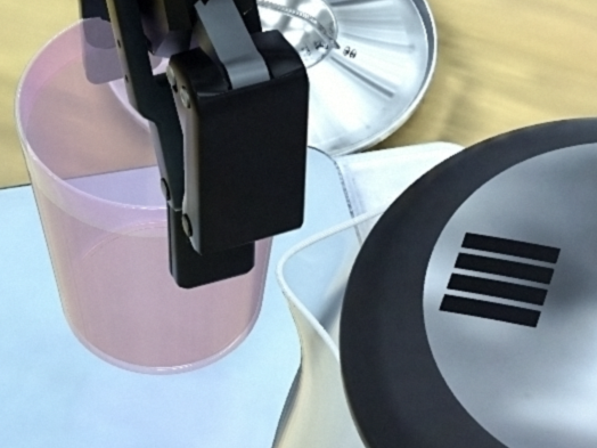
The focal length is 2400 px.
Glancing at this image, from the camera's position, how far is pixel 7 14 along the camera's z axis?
0.856m

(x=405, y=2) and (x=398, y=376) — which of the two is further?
(x=405, y=2)

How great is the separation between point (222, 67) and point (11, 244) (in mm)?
225

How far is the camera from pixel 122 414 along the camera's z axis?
71.5 cm

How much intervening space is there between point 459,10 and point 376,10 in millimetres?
31

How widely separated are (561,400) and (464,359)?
21mm

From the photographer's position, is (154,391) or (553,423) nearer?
(553,423)

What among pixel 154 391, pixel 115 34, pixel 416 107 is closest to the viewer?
pixel 115 34

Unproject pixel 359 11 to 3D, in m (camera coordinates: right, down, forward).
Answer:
(0.022, -0.075, 0.851)

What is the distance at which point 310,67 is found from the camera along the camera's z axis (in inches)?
32.63

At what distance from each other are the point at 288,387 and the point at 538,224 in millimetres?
245

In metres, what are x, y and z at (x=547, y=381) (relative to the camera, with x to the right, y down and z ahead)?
(0.048, 0.030, 0.461)

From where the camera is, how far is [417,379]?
0.466m

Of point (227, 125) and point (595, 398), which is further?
point (227, 125)

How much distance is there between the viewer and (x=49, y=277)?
0.747 metres

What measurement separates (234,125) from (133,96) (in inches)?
1.87

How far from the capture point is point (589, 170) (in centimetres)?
49.9

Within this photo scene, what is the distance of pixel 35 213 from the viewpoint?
30.06 inches

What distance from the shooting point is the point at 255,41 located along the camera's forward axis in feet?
1.816

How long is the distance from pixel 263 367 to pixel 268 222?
0.153 metres

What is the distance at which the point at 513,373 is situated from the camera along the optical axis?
0.463 m

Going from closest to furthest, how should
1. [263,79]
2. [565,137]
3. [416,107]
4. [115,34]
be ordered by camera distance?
[565,137] → [263,79] → [115,34] → [416,107]

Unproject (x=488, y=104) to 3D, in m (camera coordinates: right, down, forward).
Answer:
(0.066, -0.042, 0.833)
